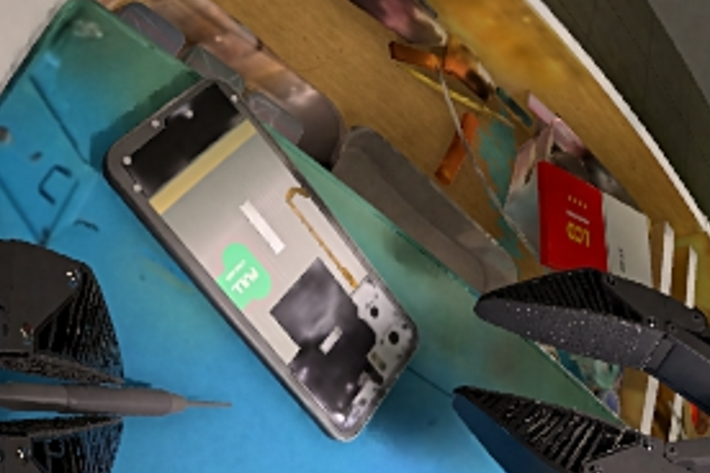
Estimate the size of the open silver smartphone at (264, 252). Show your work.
True span: about 15.5 cm
Endpoints: (153, 113), (383, 400)
Span in pixels = sqrt((383 - 153)^2 + (400 - 113)^2) = 368 px
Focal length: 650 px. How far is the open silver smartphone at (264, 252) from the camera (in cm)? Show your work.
Distance = focal length * true span / span in pixels = 650 * 15.5 / 368 = 27.4 cm
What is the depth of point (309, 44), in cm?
41.4
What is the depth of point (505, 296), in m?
0.249
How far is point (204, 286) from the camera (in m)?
0.240
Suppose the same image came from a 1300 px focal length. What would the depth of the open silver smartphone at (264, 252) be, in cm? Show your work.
Distance = focal length * true span / span in pixels = 1300 * 15.5 / 368 = 54.8 cm
